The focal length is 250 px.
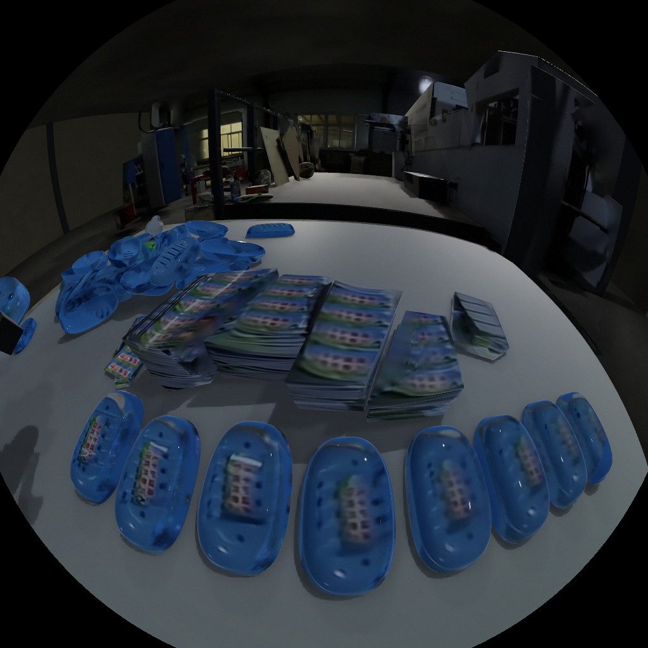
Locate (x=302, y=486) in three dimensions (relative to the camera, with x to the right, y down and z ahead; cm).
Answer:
(-1.4, 10.4, 13.3)

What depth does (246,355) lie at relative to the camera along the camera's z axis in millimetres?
185

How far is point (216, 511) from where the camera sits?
10.2 centimetres

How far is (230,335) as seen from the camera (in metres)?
0.17

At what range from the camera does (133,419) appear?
15.1 cm

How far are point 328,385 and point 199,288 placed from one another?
6.12 inches

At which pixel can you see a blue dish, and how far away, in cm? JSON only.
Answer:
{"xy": [360, 509], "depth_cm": 10.9}

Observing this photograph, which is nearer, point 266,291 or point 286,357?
point 286,357

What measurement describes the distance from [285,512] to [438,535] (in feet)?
0.30

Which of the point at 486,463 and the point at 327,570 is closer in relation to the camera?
the point at 327,570

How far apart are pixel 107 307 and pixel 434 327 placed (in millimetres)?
442

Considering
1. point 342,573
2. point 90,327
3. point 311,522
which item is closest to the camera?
point 342,573

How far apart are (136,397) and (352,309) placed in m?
0.21

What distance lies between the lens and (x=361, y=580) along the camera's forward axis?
75mm

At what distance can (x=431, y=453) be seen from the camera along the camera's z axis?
0.14 metres

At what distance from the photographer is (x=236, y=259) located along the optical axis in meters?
0.36

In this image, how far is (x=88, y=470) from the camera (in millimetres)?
97

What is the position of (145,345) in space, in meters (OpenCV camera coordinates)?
(-0.132, 0.016, 0.149)
